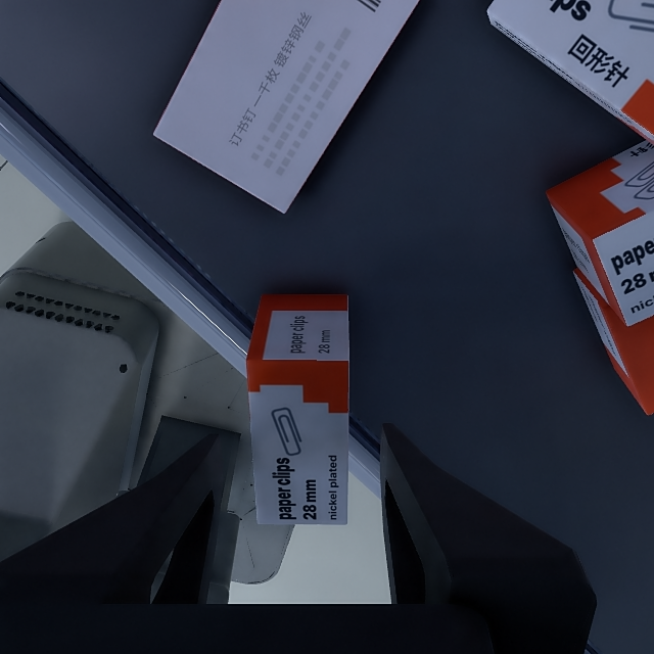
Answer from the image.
1. The spot at (428, 254) — depth? Reply in plain English.
Relative to the camera, the spot at (428, 254) sits at a depth of 19.0 cm.
2. which of the spot at (147, 386) and the spot at (193, 193) does the camera see from farther away
Reply in plain English.
As for the spot at (147, 386) and the spot at (193, 193), the farther away is the spot at (147, 386).
3. From the camera's point of view, which is nearer: the spot at (209, 0) or the spot at (528, 492)? Reply in plain English.
Comparing how far the spot at (209, 0) and the spot at (528, 492) are from the camera, the nearer is the spot at (209, 0).
